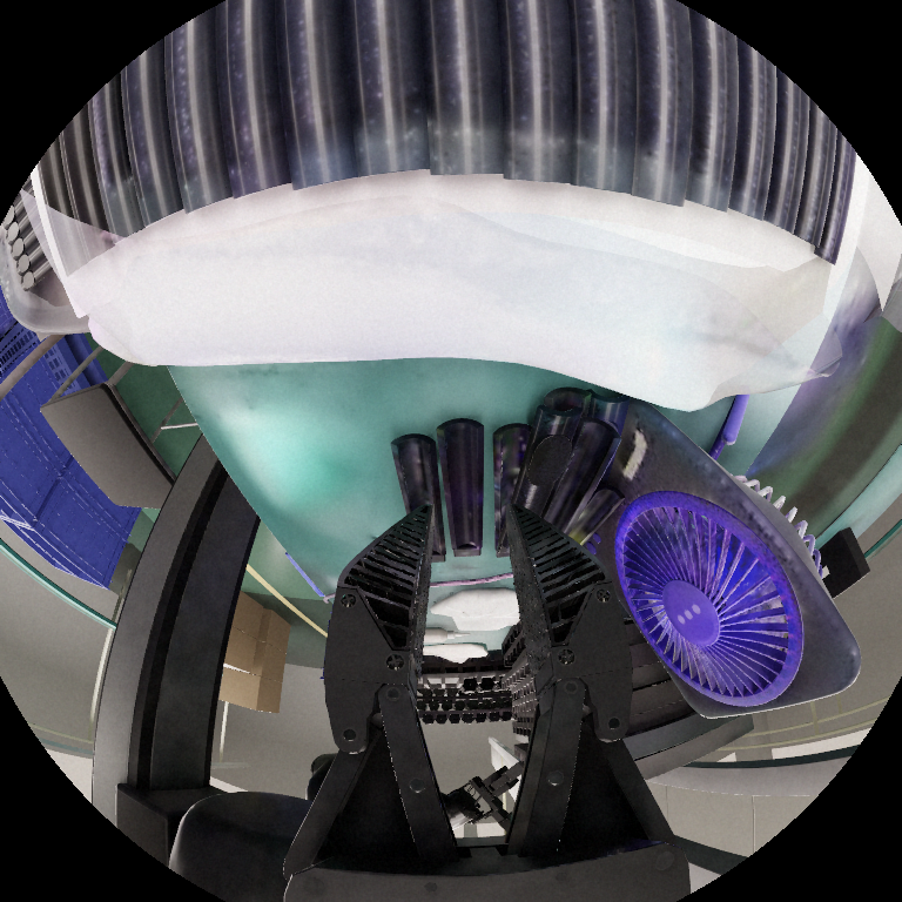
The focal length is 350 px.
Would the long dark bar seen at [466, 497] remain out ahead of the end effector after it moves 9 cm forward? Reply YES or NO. NO
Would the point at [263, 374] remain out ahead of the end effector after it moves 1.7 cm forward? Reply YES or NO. YES
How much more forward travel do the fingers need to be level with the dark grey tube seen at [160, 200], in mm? roughly 6 mm
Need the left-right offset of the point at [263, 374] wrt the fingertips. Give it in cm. left: 9.6 cm
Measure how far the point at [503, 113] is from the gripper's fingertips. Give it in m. roughly 0.148 m
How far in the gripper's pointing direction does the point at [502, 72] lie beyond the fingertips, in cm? roughly 0.8 cm
